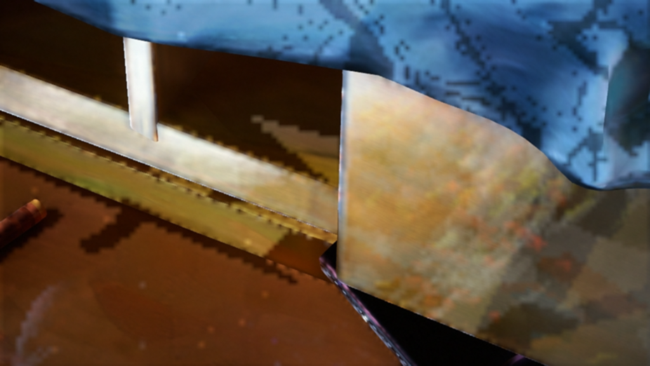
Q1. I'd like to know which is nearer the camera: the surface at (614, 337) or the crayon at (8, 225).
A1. The surface at (614, 337) is nearer.

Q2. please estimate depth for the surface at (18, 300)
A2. Approximately 29.4 inches.

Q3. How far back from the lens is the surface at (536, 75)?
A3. Around 15.7 inches.

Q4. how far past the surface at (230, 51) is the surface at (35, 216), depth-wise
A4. 13.3 inches more distance.

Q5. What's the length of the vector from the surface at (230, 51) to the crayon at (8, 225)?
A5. Roughly 13.7 inches.

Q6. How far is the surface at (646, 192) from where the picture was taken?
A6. Somewhere near 18.6 inches.

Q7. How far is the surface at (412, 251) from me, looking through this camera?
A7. It's about 20.7 inches away.

